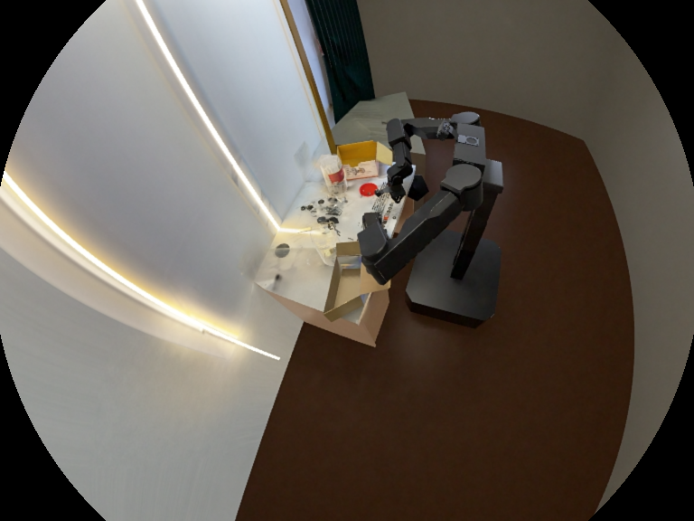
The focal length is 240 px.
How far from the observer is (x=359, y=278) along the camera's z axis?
108.0 centimetres

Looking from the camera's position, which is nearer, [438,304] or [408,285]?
[438,304]

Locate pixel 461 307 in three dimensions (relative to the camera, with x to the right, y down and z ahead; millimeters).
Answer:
(707, 293, 1381)

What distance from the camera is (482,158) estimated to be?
2.222 ft

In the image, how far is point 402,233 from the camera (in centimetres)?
65.5

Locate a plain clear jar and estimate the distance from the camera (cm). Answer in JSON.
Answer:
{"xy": [327, 247], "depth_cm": 99.2}

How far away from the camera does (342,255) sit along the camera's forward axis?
1.018 meters

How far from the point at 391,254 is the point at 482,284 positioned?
3.631ft

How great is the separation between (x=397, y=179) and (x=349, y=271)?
18.26 inches

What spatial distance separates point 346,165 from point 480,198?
83.8 cm

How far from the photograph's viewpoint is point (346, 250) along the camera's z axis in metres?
1.000

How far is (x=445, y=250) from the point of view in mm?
1595

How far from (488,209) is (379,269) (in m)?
0.613

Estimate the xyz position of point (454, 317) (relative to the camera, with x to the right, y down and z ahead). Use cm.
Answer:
(68.4, 36.1, 143.2)

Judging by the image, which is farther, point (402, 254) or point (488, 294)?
point (488, 294)

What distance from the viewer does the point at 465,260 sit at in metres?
1.258

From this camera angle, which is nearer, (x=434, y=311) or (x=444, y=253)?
(x=434, y=311)

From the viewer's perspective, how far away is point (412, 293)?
1.498m
